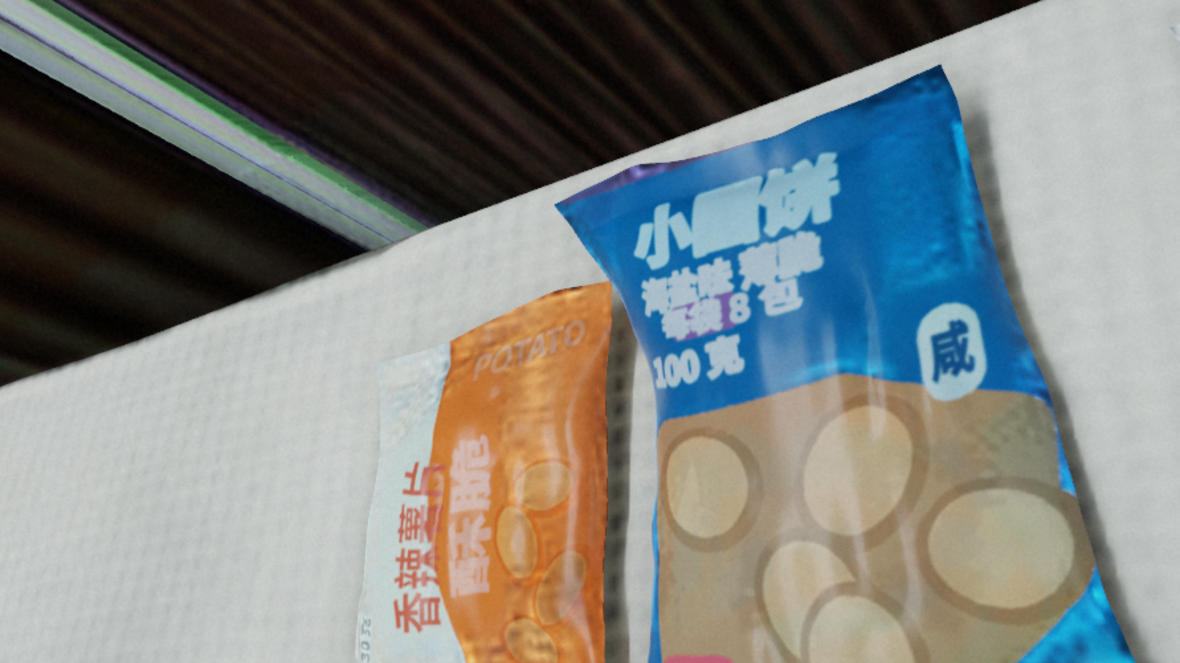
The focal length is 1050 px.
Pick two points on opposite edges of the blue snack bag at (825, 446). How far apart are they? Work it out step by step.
Physical size: about 9.9 cm
Edges: (654, 502), (1043, 376)
Size in pixels = sqrt((1043 - 654)^2 + (502 - 376)^2) = 409 px
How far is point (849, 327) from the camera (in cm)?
24.9
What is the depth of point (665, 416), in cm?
27.7
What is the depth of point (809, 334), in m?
0.252
